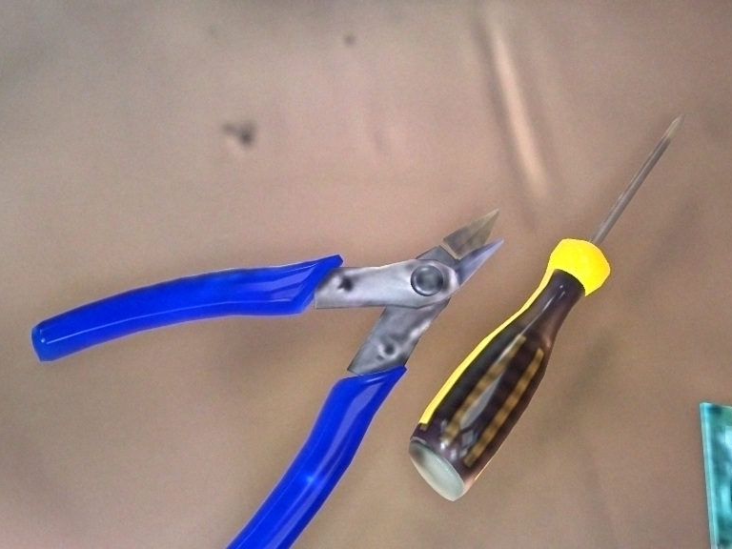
Between the blue handled pliers at (337,443) and the spot at pixel (401,296), what's the distance in inches?
Answer: Approx. 1.6 in
What distance is the blue handled pliers at (337,443) from the camera at in inches?
Answer: Approx. 7.3 in
Can you tell how far the spot at pixel (722,486) is from the camera in inches?
Answer: Approx. 7.5 in
please estimate depth for the spot at pixel (401,296)
In inches, please.
Answer: Approx. 7.8 in
Check: the spot at pixel (318,416) nearer than 20 in to camera? (Y/N)
Answer: Y
